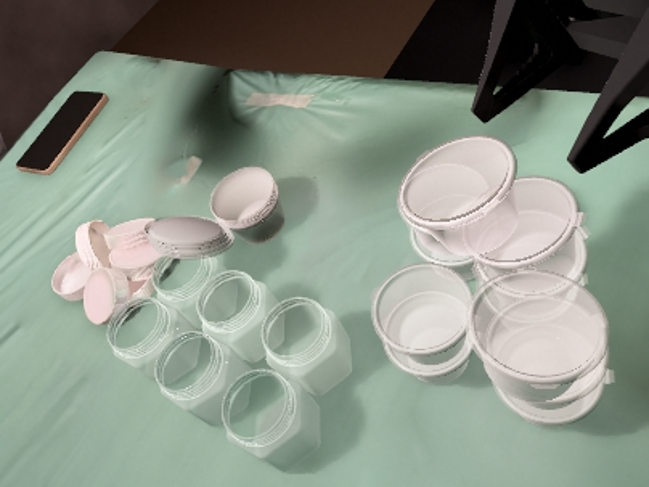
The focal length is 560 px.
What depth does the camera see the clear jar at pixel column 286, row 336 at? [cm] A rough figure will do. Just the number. 48
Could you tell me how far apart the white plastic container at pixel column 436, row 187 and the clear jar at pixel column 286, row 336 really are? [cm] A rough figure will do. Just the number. 21
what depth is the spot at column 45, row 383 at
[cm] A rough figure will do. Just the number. 56
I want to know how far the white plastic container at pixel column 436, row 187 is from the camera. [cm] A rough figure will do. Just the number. 33
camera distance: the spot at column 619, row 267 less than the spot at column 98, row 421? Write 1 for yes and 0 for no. 1
